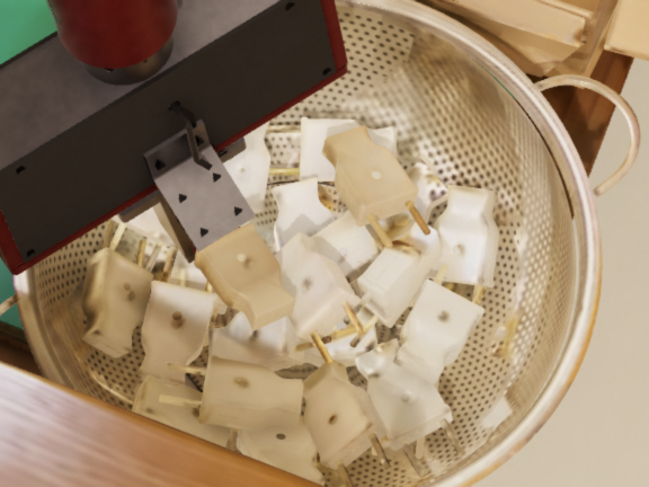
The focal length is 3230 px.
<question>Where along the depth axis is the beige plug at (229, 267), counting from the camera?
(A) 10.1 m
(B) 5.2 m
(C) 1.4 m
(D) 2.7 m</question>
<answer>C</answer>
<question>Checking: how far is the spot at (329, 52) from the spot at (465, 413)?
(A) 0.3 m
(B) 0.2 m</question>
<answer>B</answer>
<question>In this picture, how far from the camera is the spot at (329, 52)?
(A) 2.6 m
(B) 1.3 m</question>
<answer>B</answer>
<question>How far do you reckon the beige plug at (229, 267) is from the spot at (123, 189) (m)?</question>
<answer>0.1 m.</answer>
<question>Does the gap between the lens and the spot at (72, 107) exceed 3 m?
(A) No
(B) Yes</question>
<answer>A</answer>
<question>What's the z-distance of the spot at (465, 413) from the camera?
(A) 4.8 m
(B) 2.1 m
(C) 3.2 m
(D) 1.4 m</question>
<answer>D</answer>
